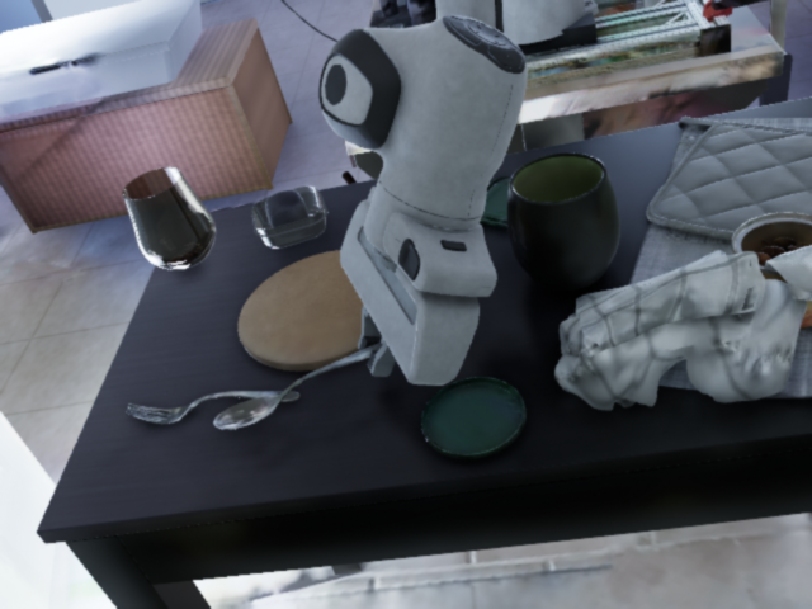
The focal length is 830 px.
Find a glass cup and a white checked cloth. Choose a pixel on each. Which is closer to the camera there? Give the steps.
Glass cup: pixel (190, 234), depth ≈ 93.8 cm
White checked cloth: pixel (717, 302), depth ≈ 62.9 cm
Depths: 62.9 < 93.8
Answer: white checked cloth
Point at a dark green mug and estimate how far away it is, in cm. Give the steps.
Location: (543, 196)
Edge pixels: (563, 152), (563, 290)
Size in pixels = 290 - 152 = 138 px
Real size ≈ 13.1 cm
Distance from the camera = focal length * real size / size in pixels = 830 * 13.1 / 138 = 78.8 cm
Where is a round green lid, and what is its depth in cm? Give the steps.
Location: (467, 429)
Edge pixels: (423, 434), (523, 401)
Size in pixels = sqrt((523 - 423)^2 + (434 - 401)^2) = 105 px
Real size ≈ 8.8 cm
Distance from the camera = focal length * real size / size in pixels = 830 * 8.8 / 105 = 69.6 cm
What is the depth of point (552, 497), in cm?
65.9
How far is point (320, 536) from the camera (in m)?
0.701
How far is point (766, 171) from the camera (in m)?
0.847
